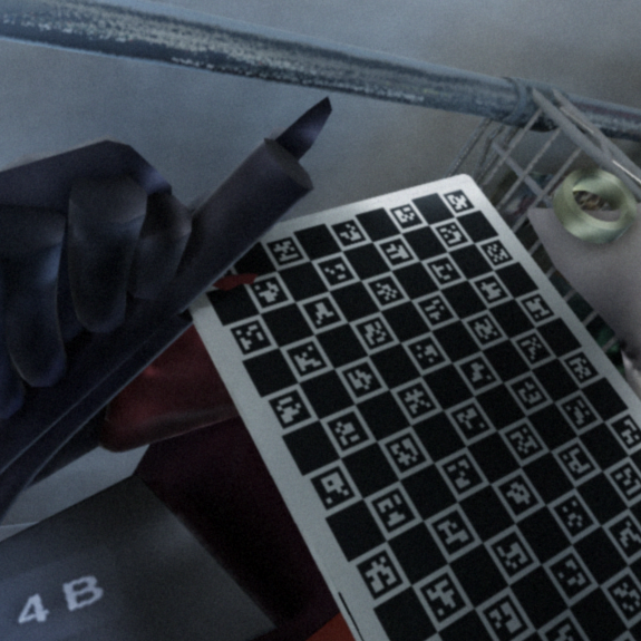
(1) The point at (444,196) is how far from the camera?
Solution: The camera is separated from the point at (444,196) by 43.0 centimeters.
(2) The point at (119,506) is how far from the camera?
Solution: The camera is separated from the point at (119,506) by 41.3 centimeters.
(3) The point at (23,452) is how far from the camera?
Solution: The camera is separated from the point at (23,452) by 37.4 centimeters.
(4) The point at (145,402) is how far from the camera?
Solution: The camera is separated from the point at (145,402) by 39.7 centimeters.
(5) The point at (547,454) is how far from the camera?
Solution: The camera is separated from the point at (547,454) by 35.1 centimeters.
